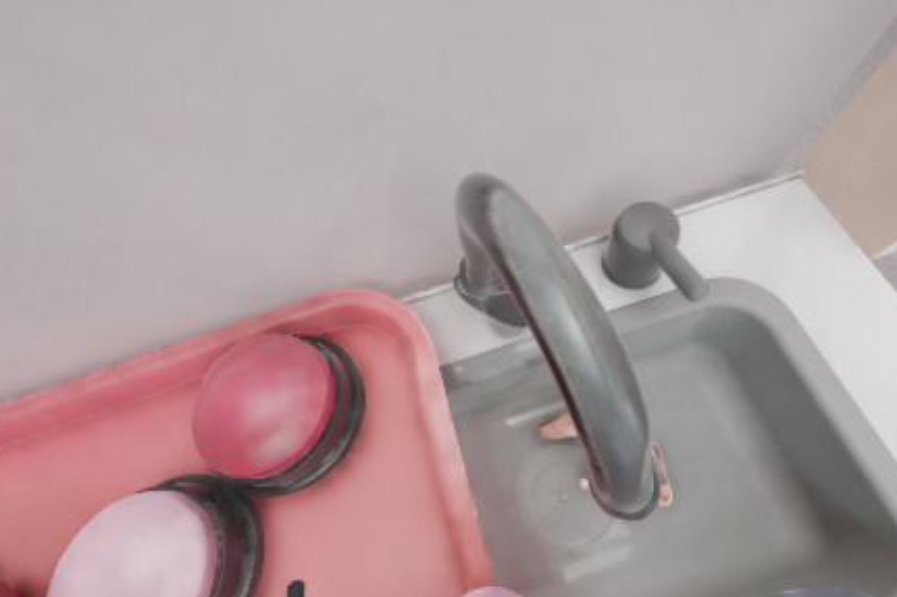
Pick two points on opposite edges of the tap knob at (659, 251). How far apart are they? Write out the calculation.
Physical size: about 4.5 cm
Endpoints: (654, 282), (668, 208)
Apparent size = sqrt((668 - 654)^2 + (282 - 208)^2) = 75 px
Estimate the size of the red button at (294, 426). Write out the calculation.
Physical size: about 8.4 cm
Endpoints: (223, 355), (336, 468)
Apparent size = sqrt((336 - 223)^2 + (468 - 355)^2) = 160 px
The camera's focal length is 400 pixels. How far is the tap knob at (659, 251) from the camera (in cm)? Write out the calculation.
Depth = focal length * physical size / apparent size = 400 * 4.5 / 75 = 24.0 cm
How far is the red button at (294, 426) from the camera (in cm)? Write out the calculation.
Depth = focal length * physical size / apparent size = 400 * 8.4 / 160 = 21.0 cm
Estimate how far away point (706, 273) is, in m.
0.244
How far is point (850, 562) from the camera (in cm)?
20.4
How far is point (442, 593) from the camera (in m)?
0.188
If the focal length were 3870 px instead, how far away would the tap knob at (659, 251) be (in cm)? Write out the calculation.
Depth = focal length * physical size / apparent size = 3870 * 4.5 / 75 = 232.2 cm
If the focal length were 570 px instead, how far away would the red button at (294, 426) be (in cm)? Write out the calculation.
Depth = focal length * physical size / apparent size = 570 * 8.4 / 160 = 29.9 cm
